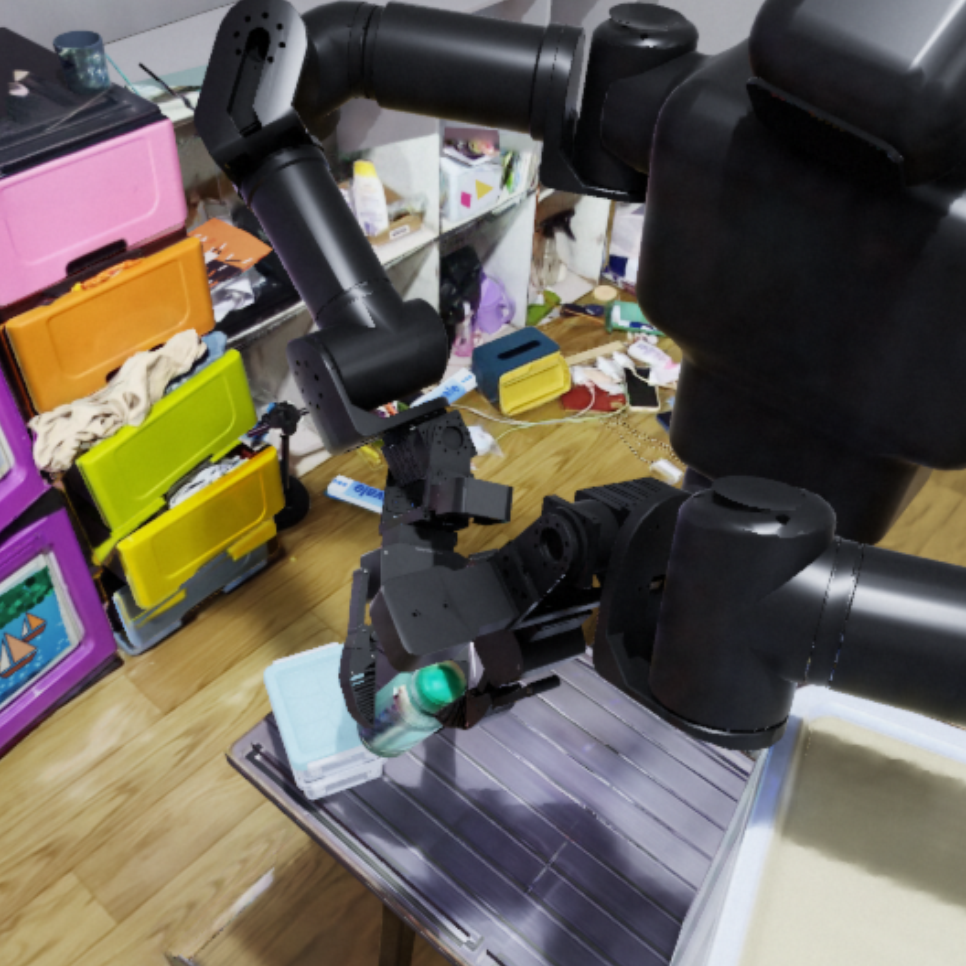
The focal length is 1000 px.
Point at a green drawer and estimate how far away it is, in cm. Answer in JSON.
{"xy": [172, 421], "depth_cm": 152.5}
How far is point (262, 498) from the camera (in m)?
1.729
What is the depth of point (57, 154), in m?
1.271
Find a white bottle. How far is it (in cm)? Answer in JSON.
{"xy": [377, 216], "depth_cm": 199.2}
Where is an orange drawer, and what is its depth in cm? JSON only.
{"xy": [70, 364], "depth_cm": 141.7}
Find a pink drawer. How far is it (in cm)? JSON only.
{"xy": [2, 231], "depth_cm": 125.8}
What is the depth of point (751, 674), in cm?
49.4
